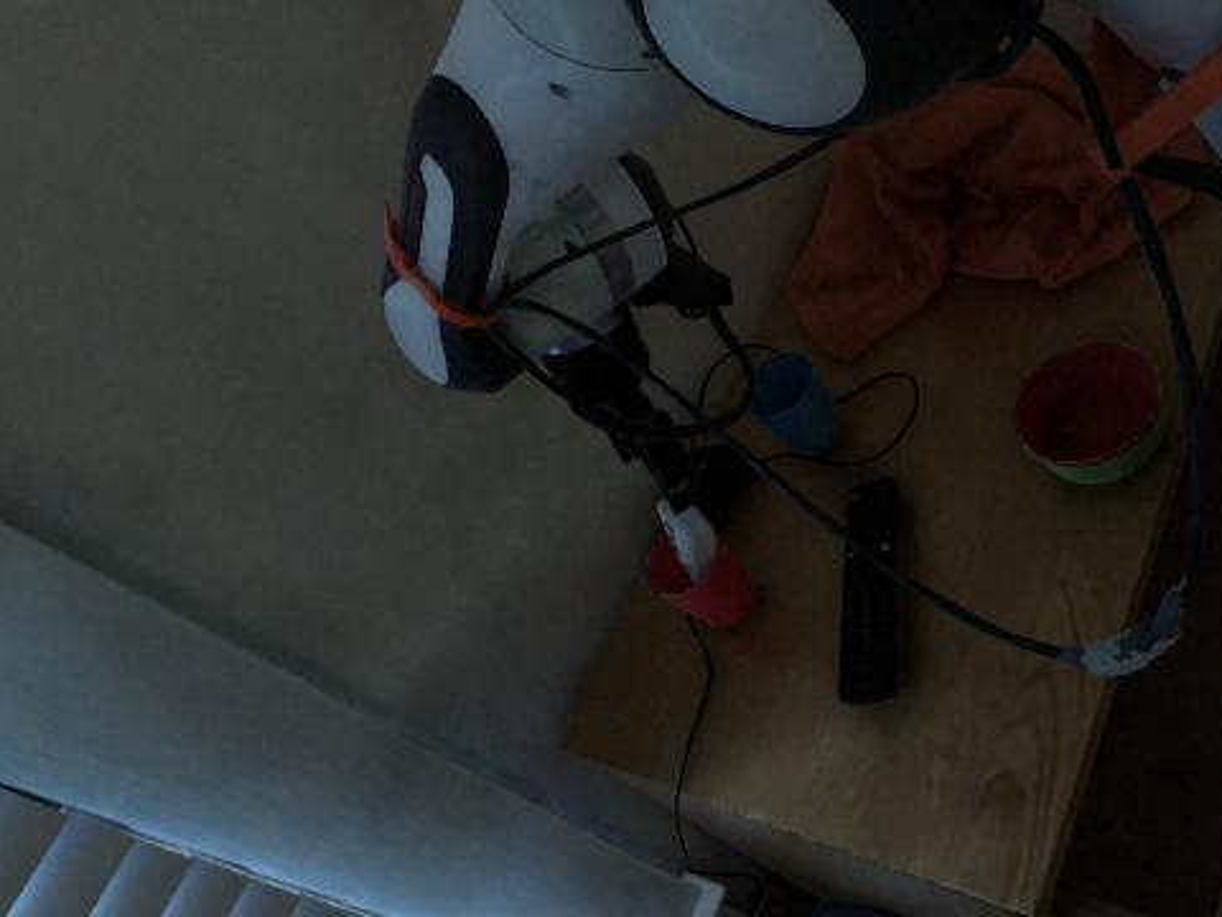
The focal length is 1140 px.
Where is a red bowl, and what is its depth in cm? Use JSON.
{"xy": [1095, 385], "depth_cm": 97.2}
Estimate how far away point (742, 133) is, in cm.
123.8
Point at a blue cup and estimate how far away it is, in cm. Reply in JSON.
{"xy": [805, 398], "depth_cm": 104.0}
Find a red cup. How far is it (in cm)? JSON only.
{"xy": [737, 592], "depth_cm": 101.3}
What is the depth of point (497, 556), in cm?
101.8
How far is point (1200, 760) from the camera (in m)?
0.989
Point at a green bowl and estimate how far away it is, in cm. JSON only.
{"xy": [1139, 452], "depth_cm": 89.0}
